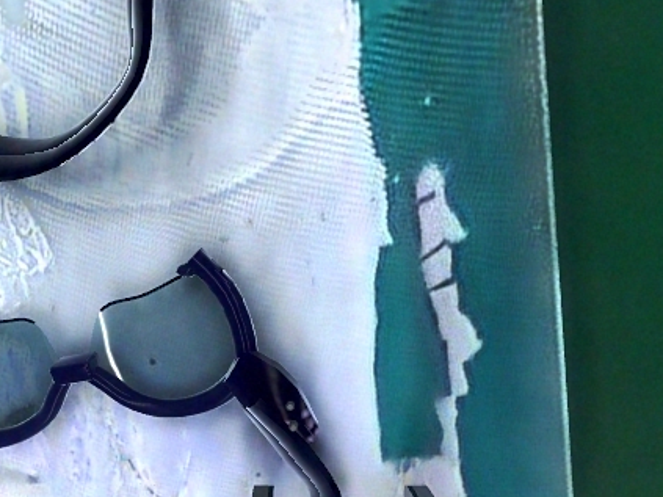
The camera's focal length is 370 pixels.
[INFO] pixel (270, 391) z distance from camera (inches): 5
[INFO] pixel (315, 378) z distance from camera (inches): 5
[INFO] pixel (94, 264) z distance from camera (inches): 5
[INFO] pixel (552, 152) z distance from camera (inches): 5
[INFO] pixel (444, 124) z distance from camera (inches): 5
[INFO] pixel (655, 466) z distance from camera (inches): 6
